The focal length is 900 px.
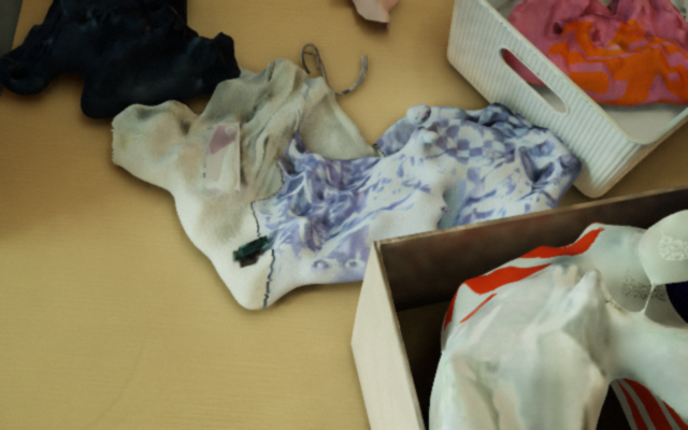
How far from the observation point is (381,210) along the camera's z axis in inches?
39.24

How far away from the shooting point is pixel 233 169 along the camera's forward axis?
1.018 m

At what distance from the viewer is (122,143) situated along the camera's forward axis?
1.028 m

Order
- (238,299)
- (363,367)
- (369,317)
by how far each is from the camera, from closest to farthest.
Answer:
(369,317) < (363,367) < (238,299)

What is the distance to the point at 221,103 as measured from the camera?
1078 millimetres

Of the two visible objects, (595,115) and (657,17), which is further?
(657,17)

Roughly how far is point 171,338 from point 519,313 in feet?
1.451

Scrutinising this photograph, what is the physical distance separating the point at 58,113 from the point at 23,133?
0.048 metres

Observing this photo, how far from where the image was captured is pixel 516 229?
78.6 centimetres

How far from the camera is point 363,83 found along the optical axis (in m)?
1.125

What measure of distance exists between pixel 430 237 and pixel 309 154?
325 mm

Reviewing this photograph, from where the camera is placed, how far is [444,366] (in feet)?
2.132

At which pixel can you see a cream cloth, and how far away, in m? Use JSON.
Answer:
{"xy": [259, 108], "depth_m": 1.068}

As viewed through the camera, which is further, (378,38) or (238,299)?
(378,38)

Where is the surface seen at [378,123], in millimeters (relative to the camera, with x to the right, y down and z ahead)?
(43, -113, 1103)

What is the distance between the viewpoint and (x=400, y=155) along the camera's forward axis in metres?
1.021

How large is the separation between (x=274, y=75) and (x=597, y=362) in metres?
0.575

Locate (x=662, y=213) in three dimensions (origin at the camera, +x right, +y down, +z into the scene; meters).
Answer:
(0.295, -0.001, 0.834)
